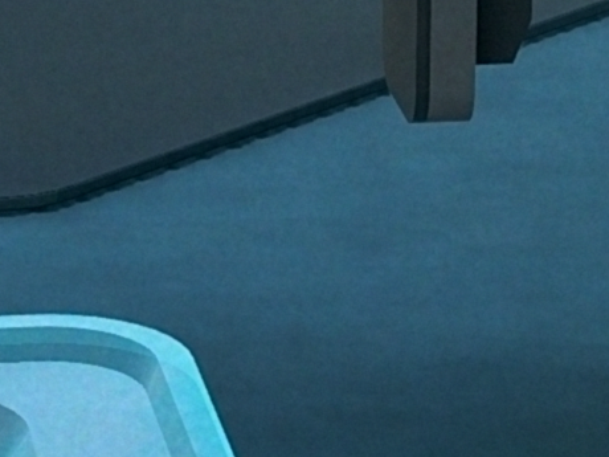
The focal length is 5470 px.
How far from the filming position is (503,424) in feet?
2.192

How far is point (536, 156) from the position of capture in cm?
76.7

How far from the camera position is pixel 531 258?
726 millimetres

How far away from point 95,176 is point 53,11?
7.9 cm

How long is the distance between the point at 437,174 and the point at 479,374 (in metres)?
0.079

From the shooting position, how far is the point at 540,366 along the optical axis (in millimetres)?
687

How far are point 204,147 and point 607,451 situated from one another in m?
0.124

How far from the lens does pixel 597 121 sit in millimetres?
782

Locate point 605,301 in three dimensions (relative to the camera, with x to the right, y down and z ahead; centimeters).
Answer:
(3.9, 0.9, 71.0)

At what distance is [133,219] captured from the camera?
742 mm

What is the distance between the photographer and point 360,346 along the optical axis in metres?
0.694

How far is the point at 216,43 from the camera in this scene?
0.809 m

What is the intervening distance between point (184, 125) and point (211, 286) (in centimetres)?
6.1

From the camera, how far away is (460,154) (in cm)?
76.8

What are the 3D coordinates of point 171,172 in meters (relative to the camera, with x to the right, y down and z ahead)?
(-0.018, -0.008, 0.760)

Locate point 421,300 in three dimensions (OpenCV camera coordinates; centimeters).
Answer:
(1.5, 0.9, 71.1)
